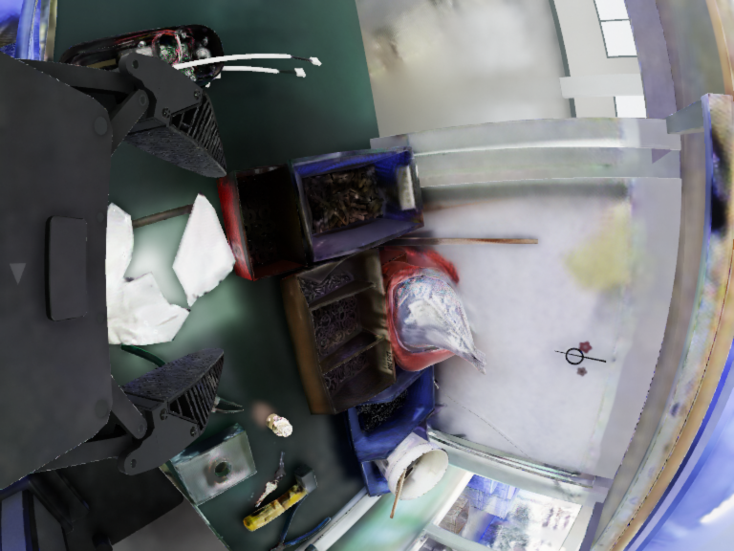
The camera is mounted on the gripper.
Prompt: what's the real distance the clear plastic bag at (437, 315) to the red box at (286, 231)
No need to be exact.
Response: The vector from the clear plastic bag at (437, 315) to the red box at (286, 231) has a length of 25 cm.

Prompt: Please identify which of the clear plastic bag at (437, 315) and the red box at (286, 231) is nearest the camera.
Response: Comparing the clear plastic bag at (437, 315) with the red box at (286, 231), the nearer to the camera is the red box.

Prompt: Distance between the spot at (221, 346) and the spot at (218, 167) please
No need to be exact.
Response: Measured point to point, the spot at (221, 346) and the spot at (218, 167) are 30 cm apart.

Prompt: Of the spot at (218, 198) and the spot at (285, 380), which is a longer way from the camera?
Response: Between the spot at (218, 198) and the spot at (285, 380), the greater distance from the camera belongs to the spot at (285, 380).

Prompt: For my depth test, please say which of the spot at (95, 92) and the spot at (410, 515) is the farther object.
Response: Of the spot at (95, 92) and the spot at (410, 515), the more distant from the viewpoint is the spot at (410, 515).

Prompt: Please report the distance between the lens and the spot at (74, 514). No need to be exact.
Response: The estimated depth of the spot at (74, 514) from the camera is 50 cm.

